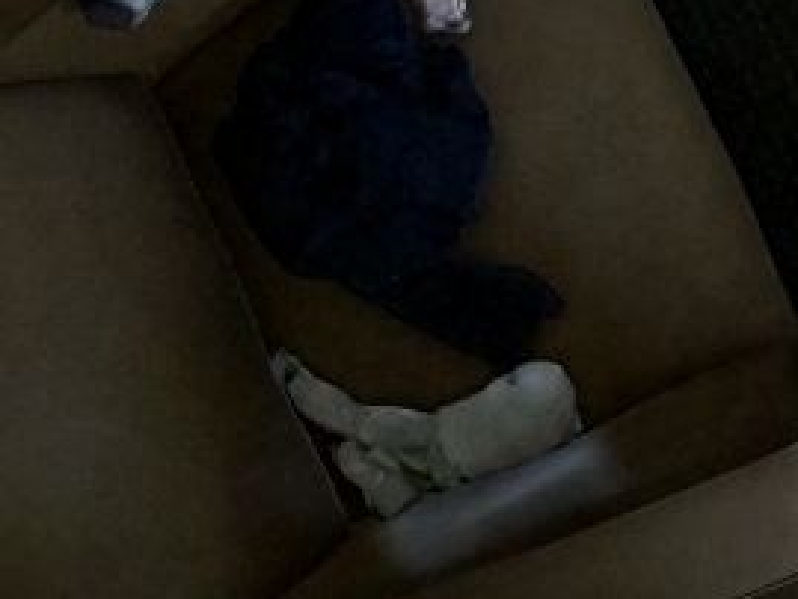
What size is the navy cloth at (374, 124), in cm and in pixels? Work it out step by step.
True size ~ 26.9 cm
Opposite edges: (252, 231), (462, 49)
Apparent size = sqrt((462 - 252)**2 + (231 - 49)**2) = 278 px
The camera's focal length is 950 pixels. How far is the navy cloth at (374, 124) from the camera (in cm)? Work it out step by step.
Distance = focal length * true size / apparent size = 950 * 26.9 / 278 = 91.9 cm
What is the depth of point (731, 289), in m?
0.88
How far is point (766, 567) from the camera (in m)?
0.66
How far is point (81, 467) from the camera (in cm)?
73.7
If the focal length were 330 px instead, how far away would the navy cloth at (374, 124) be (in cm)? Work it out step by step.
Distance = focal length * true size / apparent size = 330 * 26.9 / 278 = 31.9 cm
